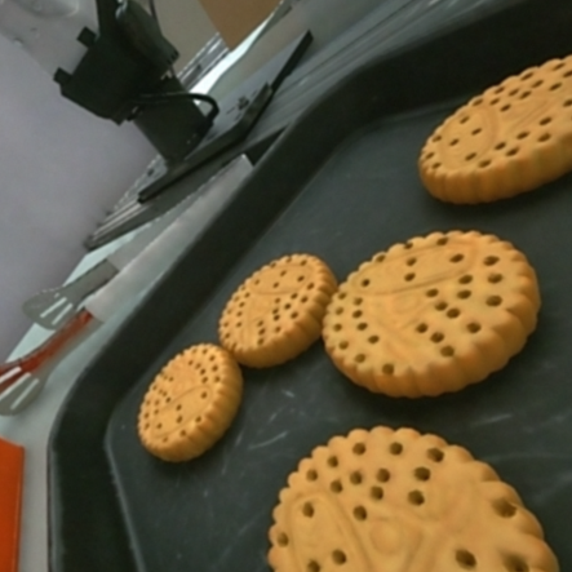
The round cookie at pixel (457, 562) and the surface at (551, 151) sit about 10.2cm from each other.
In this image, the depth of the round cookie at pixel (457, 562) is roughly 5.8cm.
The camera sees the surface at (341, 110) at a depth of 21.2cm.
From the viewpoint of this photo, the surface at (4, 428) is 24.7cm away.
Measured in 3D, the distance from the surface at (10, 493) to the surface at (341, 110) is 27.8cm.
